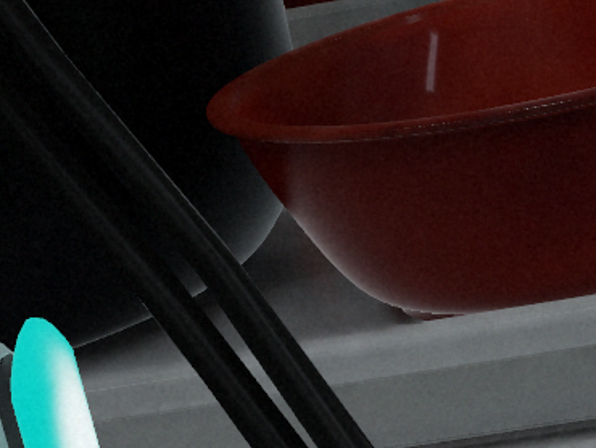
Q: Which has the larger distance to the camera, pixel 361,221 or pixel 292,435?
A: Pixel 361,221.
Q: At what distance from the camera does pixel 554,355 appear? Answer in centimeters. Roughly is fine. Write numbers in words.
A: Ninety-three centimetres.
Q: Pixel 289,42 — depth? Answer in centimeters. Roughly is fine. Write numbers in words.
A: One hundred fifteen centimetres.
Q: 200 centimetres — is pixel 593,120 closer than that to the camera?
A: Yes.
